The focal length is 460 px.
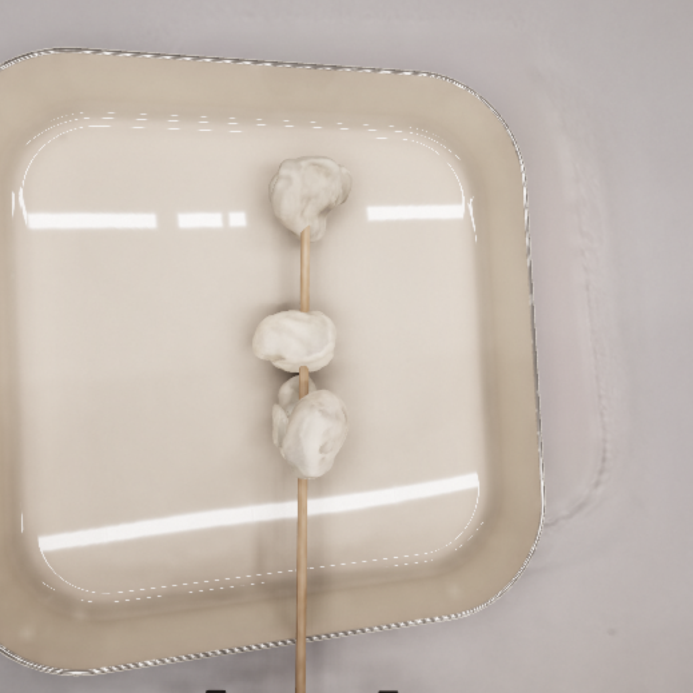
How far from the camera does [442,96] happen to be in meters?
0.14

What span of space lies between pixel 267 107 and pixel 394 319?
7.2 cm

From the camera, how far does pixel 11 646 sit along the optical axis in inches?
3.99

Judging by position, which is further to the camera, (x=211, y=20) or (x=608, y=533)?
(x=608, y=533)

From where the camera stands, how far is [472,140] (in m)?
0.14

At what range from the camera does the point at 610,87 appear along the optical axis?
16.8cm

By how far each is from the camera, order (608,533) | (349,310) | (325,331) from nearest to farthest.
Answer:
(325,331), (349,310), (608,533)

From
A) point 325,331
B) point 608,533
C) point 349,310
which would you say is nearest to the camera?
point 325,331

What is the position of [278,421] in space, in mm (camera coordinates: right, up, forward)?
(-18, -19, 116)

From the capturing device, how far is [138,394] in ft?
0.41

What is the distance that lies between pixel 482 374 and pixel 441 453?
2.8cm

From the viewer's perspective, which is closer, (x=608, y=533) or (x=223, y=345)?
(x=223, y=345)

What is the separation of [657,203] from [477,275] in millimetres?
77

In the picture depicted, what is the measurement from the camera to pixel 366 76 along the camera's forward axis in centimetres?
12.8

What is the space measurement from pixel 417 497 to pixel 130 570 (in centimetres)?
8.4

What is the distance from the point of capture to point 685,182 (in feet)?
0.57

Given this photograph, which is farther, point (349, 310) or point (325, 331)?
point (349, 310)

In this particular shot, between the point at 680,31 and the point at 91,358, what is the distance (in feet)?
0.75

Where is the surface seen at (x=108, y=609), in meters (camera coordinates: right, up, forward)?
(-0.064, -0.070, 0.119)

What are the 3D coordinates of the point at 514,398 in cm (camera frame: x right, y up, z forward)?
(4.9, -1.6, 14.0)

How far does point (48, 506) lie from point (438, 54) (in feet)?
0.59

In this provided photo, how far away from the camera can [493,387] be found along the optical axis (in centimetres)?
14.6

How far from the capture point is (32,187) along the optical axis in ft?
0.40
